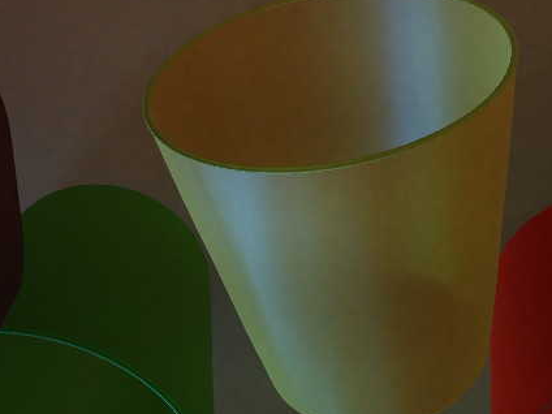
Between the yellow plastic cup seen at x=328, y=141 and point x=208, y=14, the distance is 0.044 m.
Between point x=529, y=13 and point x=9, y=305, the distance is 0.150 m.
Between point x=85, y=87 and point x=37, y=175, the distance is 0.029 m.
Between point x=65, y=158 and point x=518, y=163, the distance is 0.119 m.
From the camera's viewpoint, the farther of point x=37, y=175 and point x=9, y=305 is point x=37, y=175.
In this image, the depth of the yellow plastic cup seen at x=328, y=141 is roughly 0.252 m.
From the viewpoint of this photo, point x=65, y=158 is 0.259 m away.
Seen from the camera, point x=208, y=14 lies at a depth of 0.239 m.
